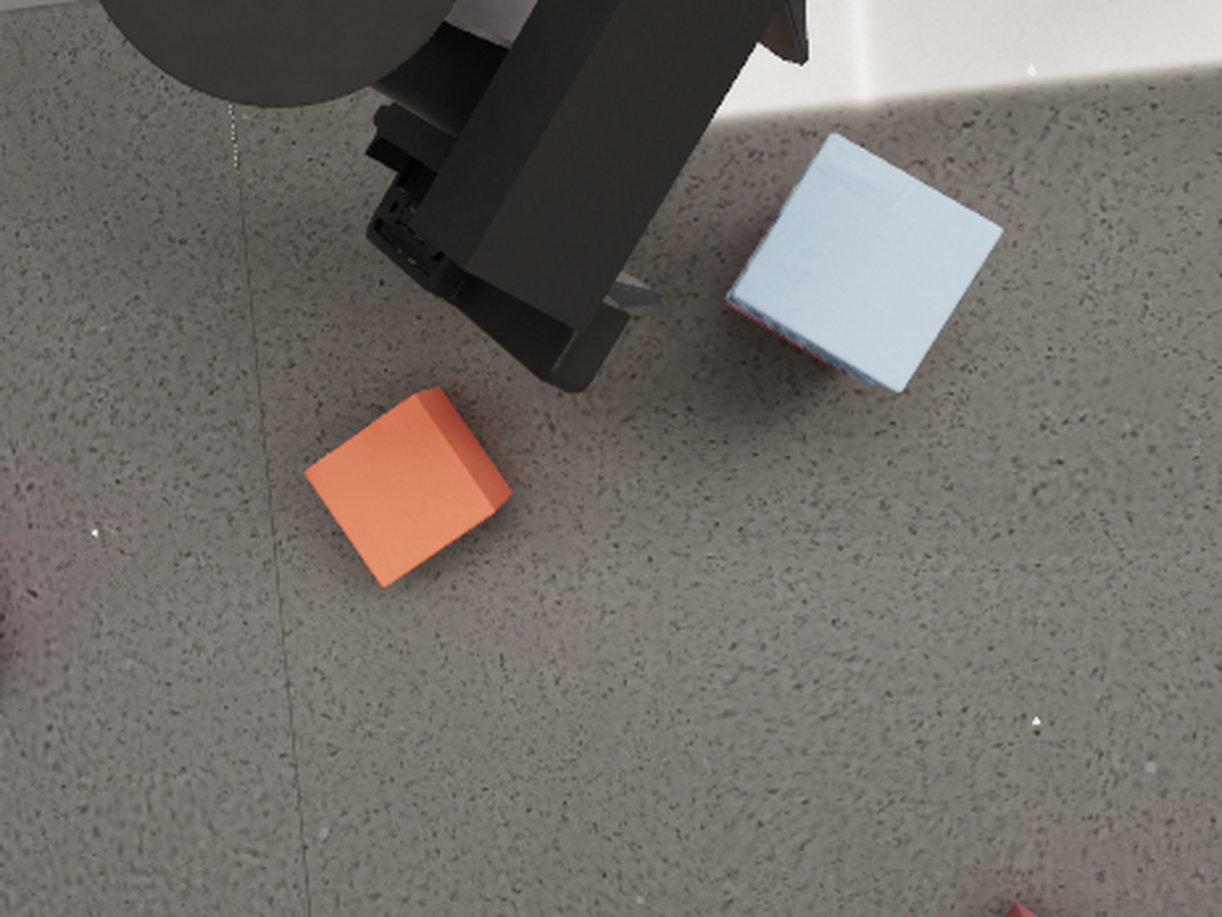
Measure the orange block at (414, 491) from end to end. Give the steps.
Actual size ≈ 5.5 cm
Endpoints: (369, 425), (449, 542)
Size in the image = √((449 − 369)² + (542 − 425)²) = 142 px
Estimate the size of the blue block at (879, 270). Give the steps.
Actual size ≈ 5.7 cm
Endpoints: (779, 210), (950, 313)
Size in the image = √((950 − 779)² + (313 − 210)²) = 200 px
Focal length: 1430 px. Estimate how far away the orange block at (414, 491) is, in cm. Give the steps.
Distance from the camera = focal length × actual size / size in the image = 1430 × 5.5 / 142 = 55.4 cm
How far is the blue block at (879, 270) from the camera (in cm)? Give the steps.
Distance from the camera = focal length × actual size / size in the image = 1430 × 5.7 / 200 = 40.8 cm
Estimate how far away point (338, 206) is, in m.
0.608
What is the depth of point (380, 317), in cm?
60.8
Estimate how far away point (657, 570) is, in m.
0.596
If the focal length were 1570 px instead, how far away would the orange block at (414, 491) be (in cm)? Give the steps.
Distance from the camera = focal length × actual size / size in the image = 1570 × 5.5 / 142 = 60.8 cm
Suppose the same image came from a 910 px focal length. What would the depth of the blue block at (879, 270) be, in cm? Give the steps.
Distance from the camera = focal length × actual size / size in the image = 910 × 5.7 / 200 = 25.9 cm
